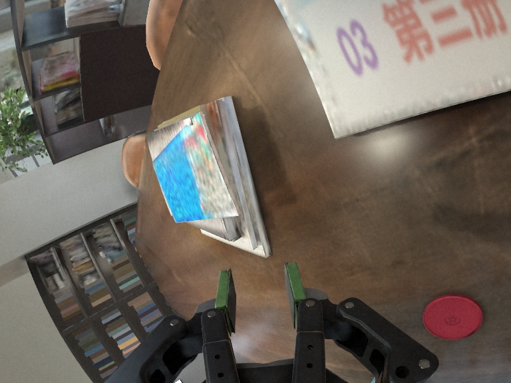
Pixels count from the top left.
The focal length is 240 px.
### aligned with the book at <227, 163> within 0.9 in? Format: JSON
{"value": false}

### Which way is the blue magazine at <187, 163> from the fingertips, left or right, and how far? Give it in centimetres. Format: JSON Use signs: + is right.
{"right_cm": -10.6}

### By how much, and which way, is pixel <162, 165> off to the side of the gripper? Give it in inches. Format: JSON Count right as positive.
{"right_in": -7.3}

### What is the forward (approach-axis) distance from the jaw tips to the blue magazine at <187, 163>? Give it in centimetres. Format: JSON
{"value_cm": 24.8}

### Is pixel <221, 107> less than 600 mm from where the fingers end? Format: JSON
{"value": true}

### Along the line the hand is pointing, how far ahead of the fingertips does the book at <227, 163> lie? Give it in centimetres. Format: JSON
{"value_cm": 24.8}

